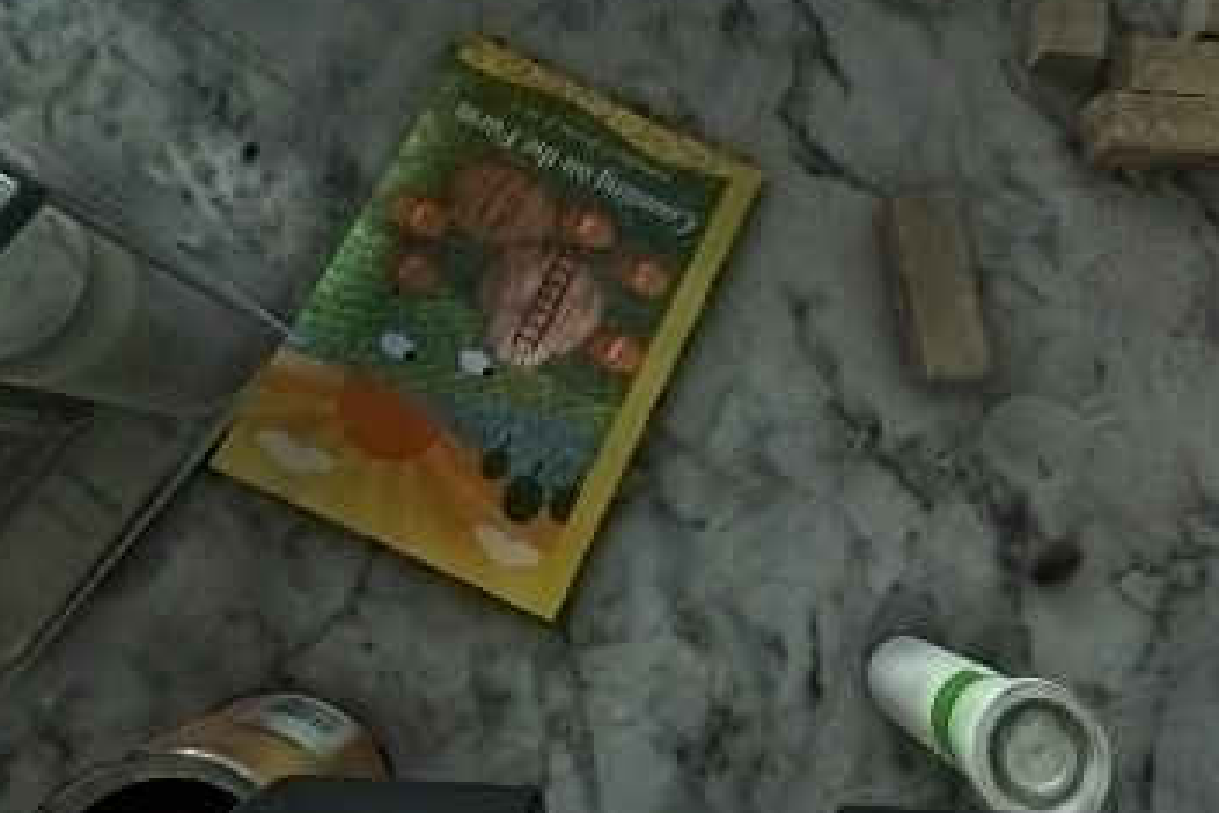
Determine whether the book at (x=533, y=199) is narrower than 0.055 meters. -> No.
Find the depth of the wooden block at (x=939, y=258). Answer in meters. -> 0.259 meters.
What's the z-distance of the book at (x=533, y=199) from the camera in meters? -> 0.263 meters.
